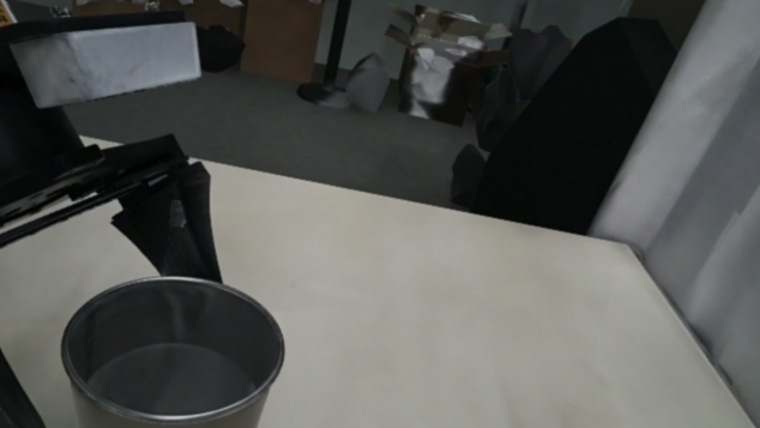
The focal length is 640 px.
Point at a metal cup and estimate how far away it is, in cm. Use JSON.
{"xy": [144, 377], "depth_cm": 28.7}
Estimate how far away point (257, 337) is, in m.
0.292
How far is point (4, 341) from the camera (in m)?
0.410
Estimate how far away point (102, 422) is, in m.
0.233
